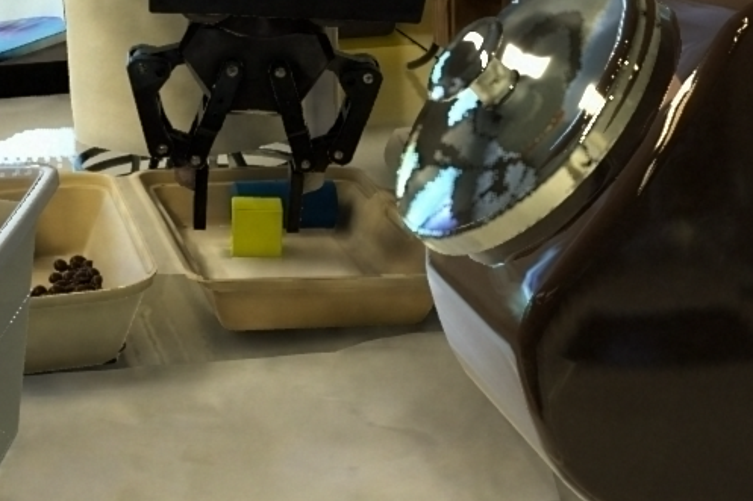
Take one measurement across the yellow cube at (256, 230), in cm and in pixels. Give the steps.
True span: about 3.4 cm
Endpoints: (256, 198), (256, 256)
Span in pixels = 256 - 198 = 58 px
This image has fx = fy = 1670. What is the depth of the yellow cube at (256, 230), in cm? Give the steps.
Distance from the camera = focal length * true span / span in pixels = 1670 * 3.4 / 58 = 97.9 cm
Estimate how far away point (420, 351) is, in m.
0.802
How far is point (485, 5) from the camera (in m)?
0.969
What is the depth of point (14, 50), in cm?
148.5
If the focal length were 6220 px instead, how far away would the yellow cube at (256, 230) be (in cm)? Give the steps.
Distance from the camera = focal length * true span / span in pixels = 6220 * 3.4 / 58 = 364.6 cm
